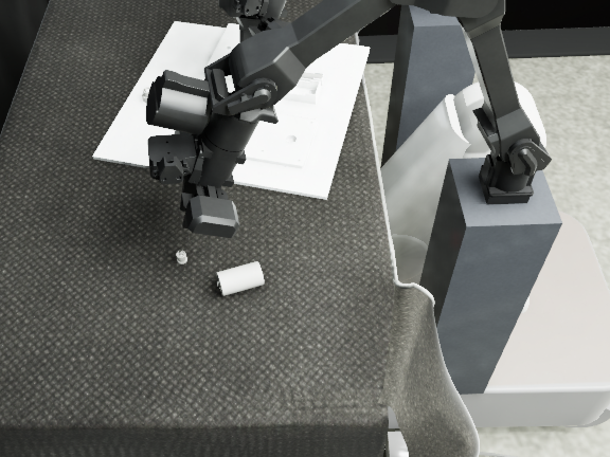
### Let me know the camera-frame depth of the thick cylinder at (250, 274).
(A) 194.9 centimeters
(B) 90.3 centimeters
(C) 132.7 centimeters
(B)

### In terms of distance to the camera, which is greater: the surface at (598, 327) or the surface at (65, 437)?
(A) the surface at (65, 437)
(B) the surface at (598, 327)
(B)

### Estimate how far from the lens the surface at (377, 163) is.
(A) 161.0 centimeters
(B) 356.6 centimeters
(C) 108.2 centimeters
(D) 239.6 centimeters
(C)

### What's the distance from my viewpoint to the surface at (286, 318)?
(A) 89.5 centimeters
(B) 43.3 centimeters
(A)

